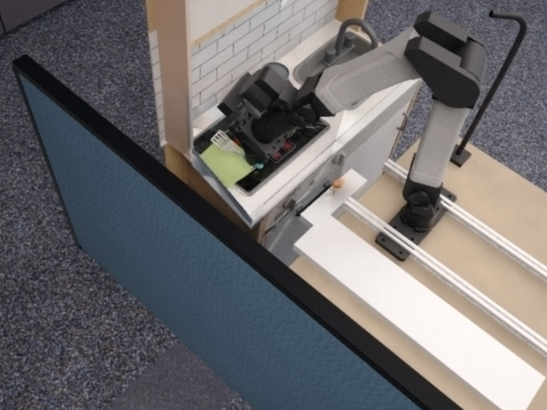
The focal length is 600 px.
Of the spot at (505,338) and the spatula located at (229,145), the shallower in depth is the spot at (505,338).
The camera's distance to the spot at (180,246) comes out to 113.2 centimetres.
The z-distance from the camera to the spot at (438,320) is 104.9 centimetres.
The camera's distance to the spot at (345,344) comes out to 89.8 centimetres.
The distance between the lens and the spot at (96,333) is 159.3 centimetres.
